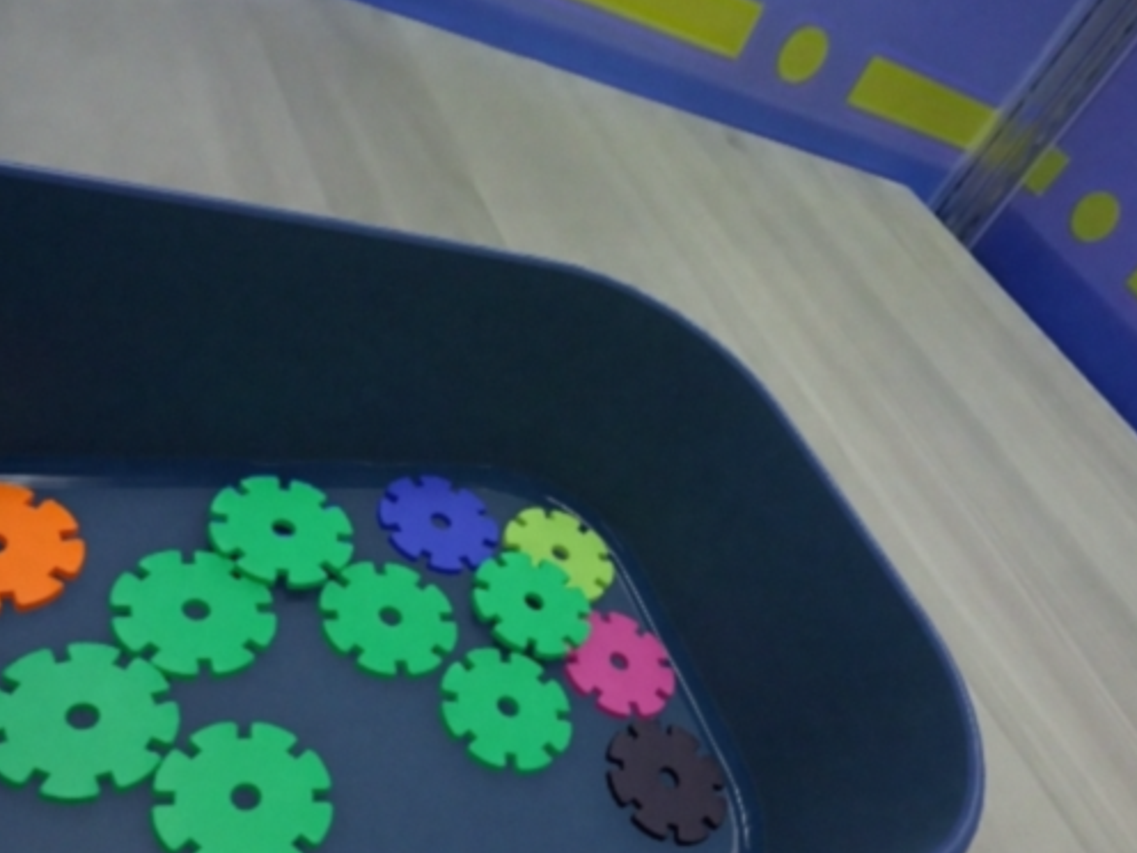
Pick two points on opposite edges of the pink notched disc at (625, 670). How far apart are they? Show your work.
Real size ≈ 2.7 cm
Endpoints: (582, 645), (669, 696)
Size in the image = √((669 - 582)² + (696 - 645)²) = 101 px
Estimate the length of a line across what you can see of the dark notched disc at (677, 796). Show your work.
Real size ≈ 3.2 cm
Endpoints: (620, 731), (710, 833)
Size in the image = √((710 - 620)² + (833 - 731)²) = 136 px
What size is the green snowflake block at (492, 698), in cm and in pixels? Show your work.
Real size ≈ 2.9 cm
Endpoints: (456, 662), (545, 751)
Size in the image = √((545 - 456)² + (751 - 662)²) = 126 px
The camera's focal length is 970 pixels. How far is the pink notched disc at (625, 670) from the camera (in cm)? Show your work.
Depth = focal length · real size / size in the image = 970 · 2.7 / 101 = 25.9 cm
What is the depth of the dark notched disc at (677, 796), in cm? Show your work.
Depth = focal length · real size / size in the image = 970 · 3.2 / 136 = 22.8 cm
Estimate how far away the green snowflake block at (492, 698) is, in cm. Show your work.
Depth = focal length · real size / size in the image = 970 · 2.9 / 126 = 22.3 cm
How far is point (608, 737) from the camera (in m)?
0.237
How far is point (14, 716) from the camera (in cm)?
17.3
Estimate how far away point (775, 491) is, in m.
0.245
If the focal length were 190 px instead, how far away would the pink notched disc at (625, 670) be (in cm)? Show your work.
Depth = focal length · real size / size in the image = 190 · 2.7 / 101 = 5.1 cm
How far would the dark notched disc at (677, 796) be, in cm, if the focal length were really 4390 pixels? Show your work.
Depth = focal length · real size / size in the image = 4390 · 3.2 / 136 = 103.3 cm
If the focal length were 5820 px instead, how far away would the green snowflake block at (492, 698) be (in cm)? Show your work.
Depth = focal length · real size / size in the image = 5820 · 2.9 / 126 = 134.0 cm
